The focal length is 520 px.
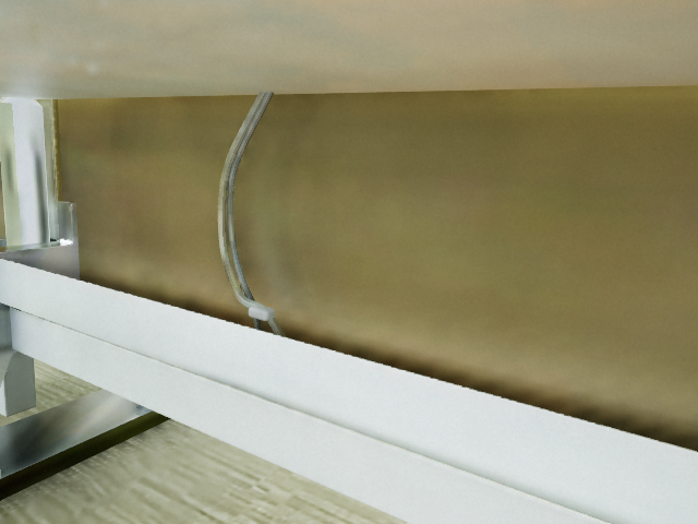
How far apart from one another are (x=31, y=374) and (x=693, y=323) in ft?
4.542

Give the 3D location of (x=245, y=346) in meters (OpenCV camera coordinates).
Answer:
(-0.113, 0.093, 0.566)

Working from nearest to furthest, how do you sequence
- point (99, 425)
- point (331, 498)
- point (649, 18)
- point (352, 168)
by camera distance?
point (649, 18)
point (352, 168)
point (331, 498)
point (99, 425)

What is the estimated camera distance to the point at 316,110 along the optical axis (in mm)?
668

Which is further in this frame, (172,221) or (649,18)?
(172,221)

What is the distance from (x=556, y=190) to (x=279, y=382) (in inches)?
13.83

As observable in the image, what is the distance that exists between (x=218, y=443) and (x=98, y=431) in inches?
10.03

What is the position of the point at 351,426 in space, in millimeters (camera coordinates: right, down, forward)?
(3, 161, 505)

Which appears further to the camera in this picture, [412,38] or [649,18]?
[412,38]

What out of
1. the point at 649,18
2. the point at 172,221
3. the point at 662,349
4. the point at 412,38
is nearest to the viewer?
the point at 649,18

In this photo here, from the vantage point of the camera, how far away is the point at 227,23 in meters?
0.315

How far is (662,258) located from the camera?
1.607 ft

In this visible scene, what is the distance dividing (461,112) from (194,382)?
1.537ft

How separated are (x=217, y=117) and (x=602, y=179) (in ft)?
1.726

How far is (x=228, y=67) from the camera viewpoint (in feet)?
1.551

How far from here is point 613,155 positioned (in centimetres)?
50.0

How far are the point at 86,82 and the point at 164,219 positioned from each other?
0.848ft

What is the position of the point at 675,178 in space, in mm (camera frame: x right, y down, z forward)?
(302, -77, 476)

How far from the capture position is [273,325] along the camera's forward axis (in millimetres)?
657

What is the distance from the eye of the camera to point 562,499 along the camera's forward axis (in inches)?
16.05

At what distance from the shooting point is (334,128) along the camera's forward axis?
65.8cm

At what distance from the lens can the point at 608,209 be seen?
0.508 metres

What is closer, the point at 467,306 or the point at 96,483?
the point at 467,306
